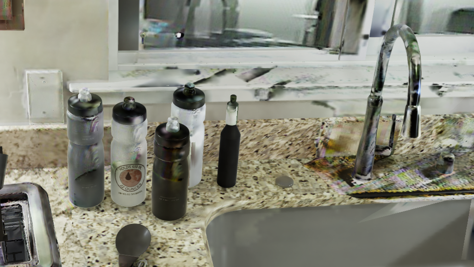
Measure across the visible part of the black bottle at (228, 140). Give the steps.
True size ≈ 4.3 cm
Edges: (219, 140), (240, 142)
Size in the image = sqrt((240 - 219)^2 + (142 - 140)^2) = 21 px
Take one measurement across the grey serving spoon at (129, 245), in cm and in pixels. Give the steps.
True size ≈ 6.4 cm
Edges: (115, 245), (149, 245)
Size in the image = 149 - 115 = 34 px
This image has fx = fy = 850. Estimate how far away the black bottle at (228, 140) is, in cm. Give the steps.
Depth = focal length * true size / size in the image = 850 * 4.3 / 21 = 174.0 cm
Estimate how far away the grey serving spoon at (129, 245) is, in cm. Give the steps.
Depth = focal length * true size / size in the image = 850 * 6.4 / 34 = 160.0 cm
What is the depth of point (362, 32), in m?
1.90
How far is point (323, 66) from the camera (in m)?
1.92
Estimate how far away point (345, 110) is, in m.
1.93
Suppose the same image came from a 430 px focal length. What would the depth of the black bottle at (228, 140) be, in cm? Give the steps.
Depth = focal length * true size / size in the image = 430 * 4.3 / 21 = 88.0 cm
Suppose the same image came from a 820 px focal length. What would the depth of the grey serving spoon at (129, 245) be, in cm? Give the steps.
Depth = focal length * true size / size in the image = 820 * 6.4 / 34 = 154.4 cm
